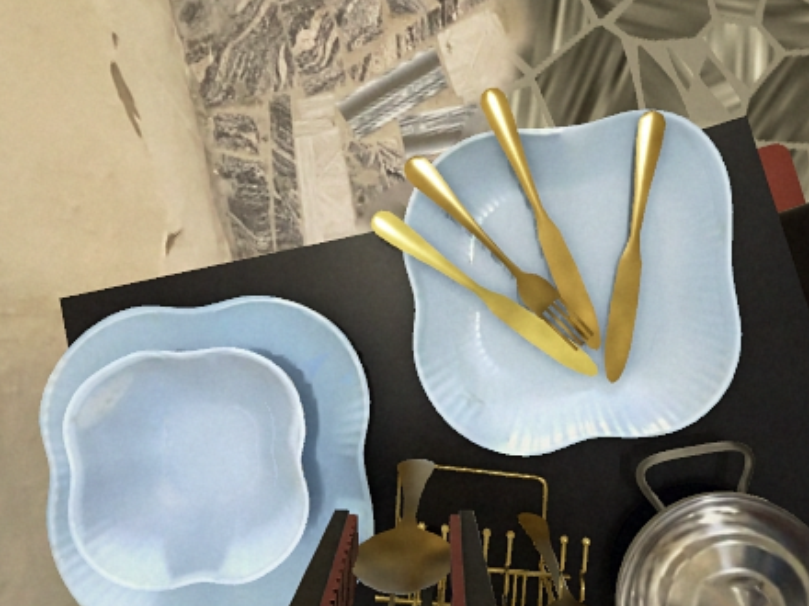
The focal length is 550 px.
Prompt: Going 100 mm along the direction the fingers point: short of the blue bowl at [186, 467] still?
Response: yes

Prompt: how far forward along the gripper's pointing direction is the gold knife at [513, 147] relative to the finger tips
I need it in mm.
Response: 273 mm

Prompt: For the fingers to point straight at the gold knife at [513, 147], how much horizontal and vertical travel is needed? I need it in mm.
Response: right: 69 mm, up: 158 mm

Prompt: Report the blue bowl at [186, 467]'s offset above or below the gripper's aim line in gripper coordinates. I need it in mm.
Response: down: 92 mm

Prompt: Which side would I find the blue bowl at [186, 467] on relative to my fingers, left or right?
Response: left

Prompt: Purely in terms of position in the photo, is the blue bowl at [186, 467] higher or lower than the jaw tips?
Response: higher

